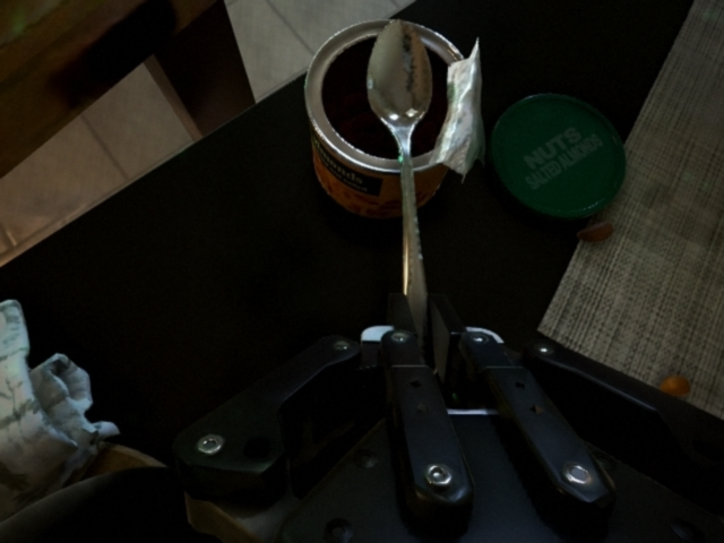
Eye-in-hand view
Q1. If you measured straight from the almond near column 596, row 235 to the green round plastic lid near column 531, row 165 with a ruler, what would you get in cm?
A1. 5.9

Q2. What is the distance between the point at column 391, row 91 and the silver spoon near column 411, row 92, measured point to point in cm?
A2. 1.0

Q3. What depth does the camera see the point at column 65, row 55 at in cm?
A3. 31.5

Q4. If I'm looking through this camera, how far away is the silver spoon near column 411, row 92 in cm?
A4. 20.7

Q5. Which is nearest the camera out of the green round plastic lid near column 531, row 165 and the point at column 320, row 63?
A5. point at column 320, row 63

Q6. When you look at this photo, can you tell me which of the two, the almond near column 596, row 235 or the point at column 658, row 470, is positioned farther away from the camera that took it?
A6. almond near column 596, row 235

